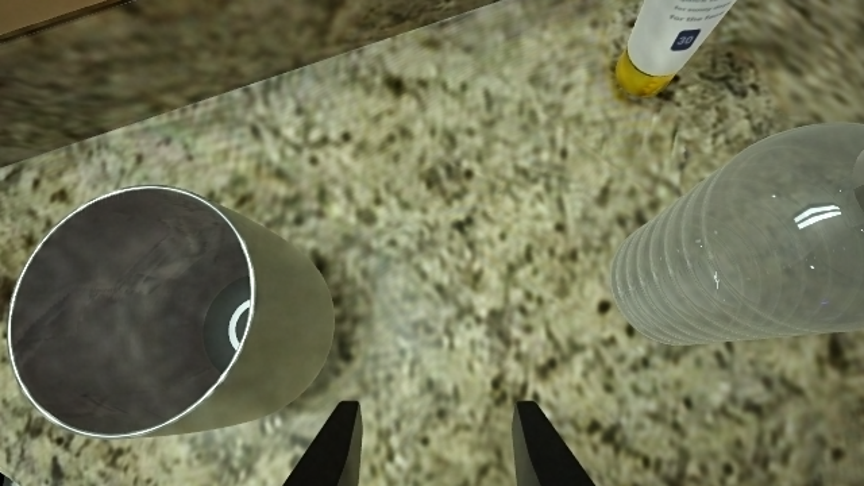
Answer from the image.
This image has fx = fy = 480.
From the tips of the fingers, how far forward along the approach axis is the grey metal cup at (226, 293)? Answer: 0.126 meters
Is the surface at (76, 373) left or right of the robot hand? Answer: left
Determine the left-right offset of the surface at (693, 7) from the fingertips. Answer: right 0.114 meters
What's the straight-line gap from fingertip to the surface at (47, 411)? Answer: 0.122 meters
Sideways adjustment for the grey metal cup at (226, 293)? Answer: left 0.107 meters
